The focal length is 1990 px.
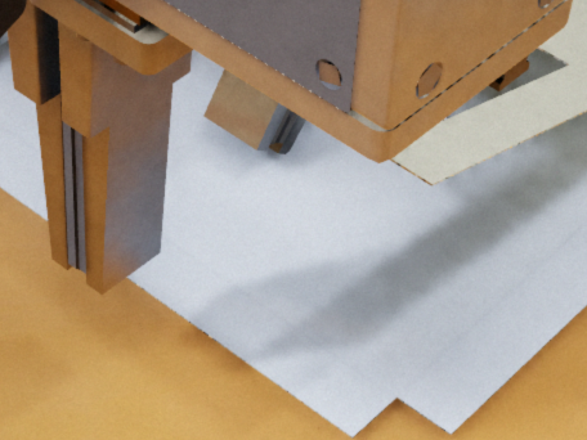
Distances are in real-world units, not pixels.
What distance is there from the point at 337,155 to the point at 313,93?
0.535ft

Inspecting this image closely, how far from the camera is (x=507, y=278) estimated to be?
405 millimetres

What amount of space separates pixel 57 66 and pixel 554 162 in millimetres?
136

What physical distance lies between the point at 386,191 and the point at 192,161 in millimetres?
42

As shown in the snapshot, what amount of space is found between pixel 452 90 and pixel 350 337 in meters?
0.13

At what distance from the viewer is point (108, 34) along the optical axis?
29.6cm

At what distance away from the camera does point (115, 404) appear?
383 mm

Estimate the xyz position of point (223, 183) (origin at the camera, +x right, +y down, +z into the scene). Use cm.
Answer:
(-1.5, -0.8, 42.1)

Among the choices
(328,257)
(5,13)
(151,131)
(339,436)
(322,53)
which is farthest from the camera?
(328,257)

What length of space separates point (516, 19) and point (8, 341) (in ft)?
0.52

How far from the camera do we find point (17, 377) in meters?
0.39

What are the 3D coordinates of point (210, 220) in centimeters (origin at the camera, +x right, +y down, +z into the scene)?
(-1.7, 0.0, 41.3)

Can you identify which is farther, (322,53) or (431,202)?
(431,202)

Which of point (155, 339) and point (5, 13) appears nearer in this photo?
point (5, 13)

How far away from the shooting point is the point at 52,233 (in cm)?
36.4

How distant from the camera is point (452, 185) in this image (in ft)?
1.39

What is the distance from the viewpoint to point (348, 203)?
1.371 feet

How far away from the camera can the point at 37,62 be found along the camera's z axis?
328 mm

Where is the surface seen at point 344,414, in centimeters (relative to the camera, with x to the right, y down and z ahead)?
(1.0, 3.7, 38.0)

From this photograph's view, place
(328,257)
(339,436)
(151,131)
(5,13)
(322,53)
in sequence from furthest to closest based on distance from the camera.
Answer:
(328,257) > (339,436) > (151,131) > (5,13) > (322,53)

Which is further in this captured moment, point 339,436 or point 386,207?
point 386,207

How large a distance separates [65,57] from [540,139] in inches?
5.68

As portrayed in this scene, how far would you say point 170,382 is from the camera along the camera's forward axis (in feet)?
1.27
